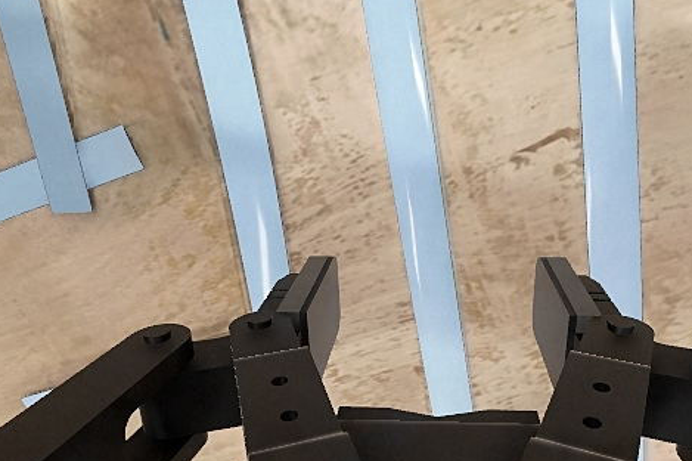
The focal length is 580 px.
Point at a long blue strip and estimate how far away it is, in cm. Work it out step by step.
Pixel: (614, 24)
Endpoints: (575, 11), (634, 10)
Size in pixels = sqrt((634 - 575)^2 + (11 - 10)^2) = 59 px
True size: about 3.9 cm
Depth = focal length * true size / size in pixels = 580 * 3.9 / 59 = 38.3 cm
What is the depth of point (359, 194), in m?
0.455
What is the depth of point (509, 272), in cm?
47.0
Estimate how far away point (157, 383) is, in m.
0.101
